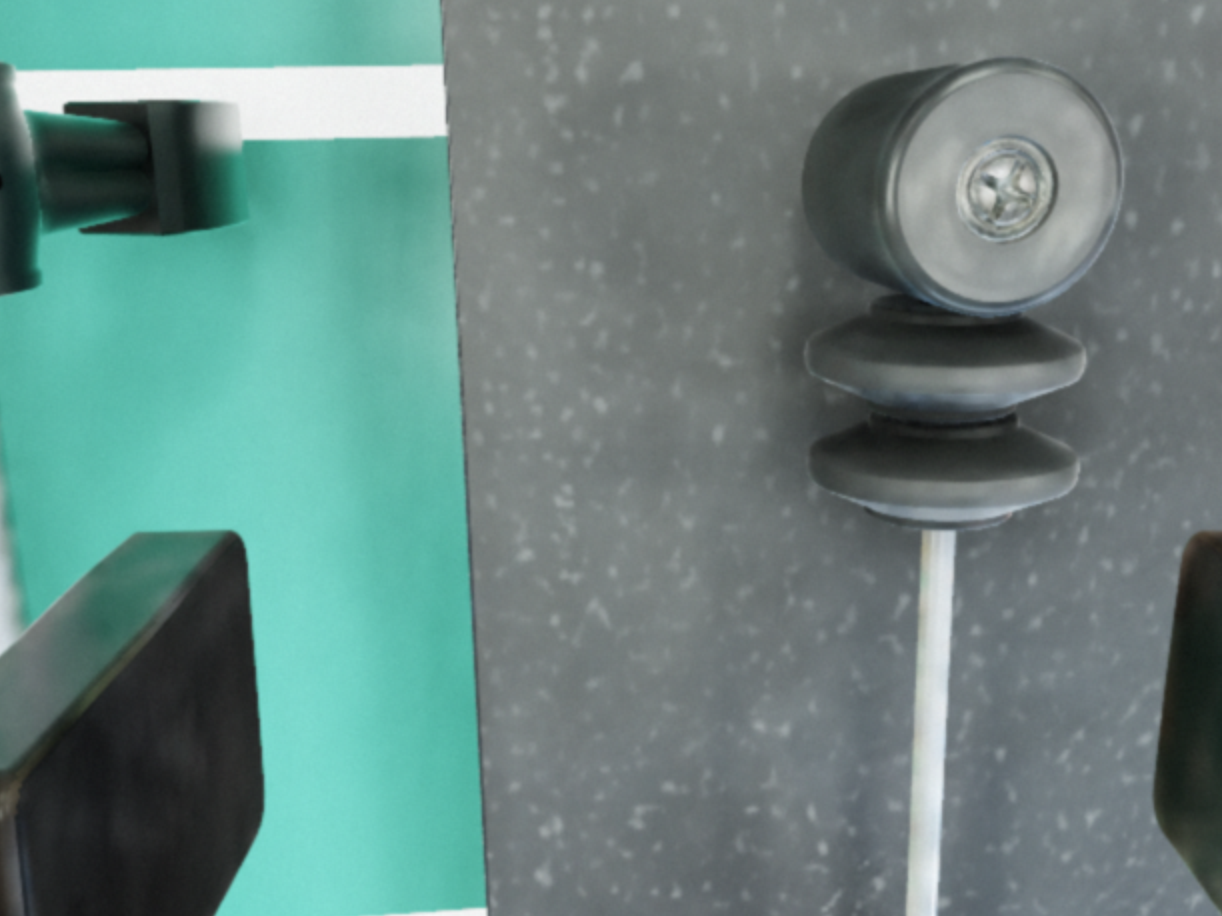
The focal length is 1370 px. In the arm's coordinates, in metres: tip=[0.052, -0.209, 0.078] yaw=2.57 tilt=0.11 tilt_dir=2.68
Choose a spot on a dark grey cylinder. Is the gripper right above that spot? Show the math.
Dark grey cylinder: pixel (973, 179)
Spot straight below the gripper: (595, 408)
Error right in the image ~ 0.036 m
Error up in the image ~ 0.030 m
Image right, in the arm's axes = (cos(yaw), sin(yaw)) = (cos(2.57), sin(2.57)) = (-0.841, 0.541)
Image up, in the arm's axes = (-sin(yaw), cos(yaw)) = (-0.541, -0.841)
Move = error right * image right + error up * image up = 0.036 * (-0.841, 0.541) + 0.030 * (-0.541, -0.841) = (-0.047, -0.006) m
Goal = tip + move = (0.052, -0.209) + (-0.047, -0.006) = (0.005, -0.215) m
Length of the move = sqrt((-0.047)**2 + (-0.006)**2) = 0.047 m
Lined up (within 0.02 m)? 0.047 >= 0.02, so no
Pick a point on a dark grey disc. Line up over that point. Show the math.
Dark grey disc: pixel (903, 453)
Spot straight below the gripper: (595, 408)
Error right in the image ~ 0.032 m
Error up in the image ~ 0.000 m
Image right, in the arm's axes = (cos(yaw), sin(yaw)) = (cos(2.57), sin(2.57)) = (-0.841, 0.541)
Image up, in the arm's axes = (-sin(yaw), cos(yaw)) = (-0.541, -0.841)
Move = error right * image right + error up * image up = 0.032 * (-0.841, 0.541) + 0.000 * (-0.541, -0.841) = (-0.027, 0.017) m
Goal = tip + move = (0.052, -0.209) + (-0.027, 0.017) = (0.025, -0.192) m
Length of the move = sqrt((-0.027)**2 + 0.017**2) = 0.032 m
Lined up before moving (within 0.02 m)? 0.032 >= 0.02, so no
